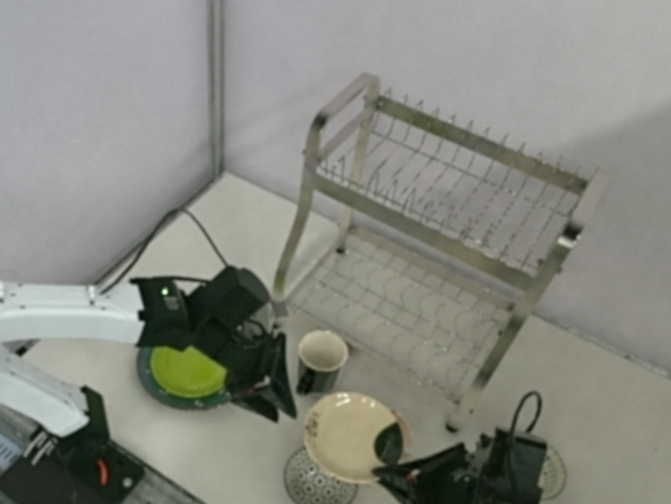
Depth-wise, the point at (216,28) or the cream plate near (342,446): which comes first?
cream plate near (342,446)
For this image, determine the depth of the point at (176,22). (in cm) Just the number.
116.1
If I'm looking through this camera, how far away is the silver dish rack near (535,169) (cm)? Just the number.
101.1
How far back from the lens is the point at (266,189) (cm)? Just the number.
146.7
Depth estimate for the point at (555,441), please. (in cm) Just the number.
106.5
Find the depth of the point at (638,421). (in cm) Just the number.
112.6
Roughly how far is the silver dish rack near (535,169) from the cream plate near (342,446) in the actual scene (cm)? Just the number.
53.0
Which object has the greater depth, the point at (355,501) or the point at (510,195)?
point at (510,195)
